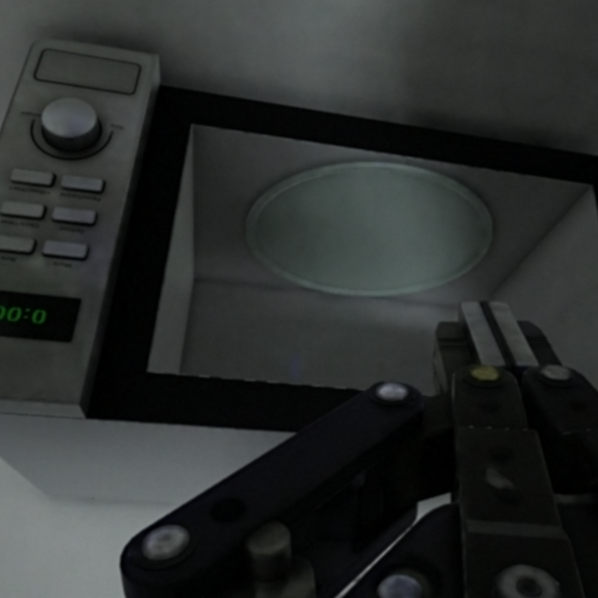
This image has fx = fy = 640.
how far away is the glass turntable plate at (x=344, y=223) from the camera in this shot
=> 20.9 inches.
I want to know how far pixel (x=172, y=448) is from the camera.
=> 15.7 inches.
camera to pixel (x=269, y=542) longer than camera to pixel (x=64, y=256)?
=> No.
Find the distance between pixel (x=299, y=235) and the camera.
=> 21.7 inches.
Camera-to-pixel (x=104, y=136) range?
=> 15.5 inches.
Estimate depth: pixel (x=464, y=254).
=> 22.2 inches.
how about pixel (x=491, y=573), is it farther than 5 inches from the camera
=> No.
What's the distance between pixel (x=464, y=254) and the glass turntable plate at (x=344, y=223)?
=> 4.6 inches.
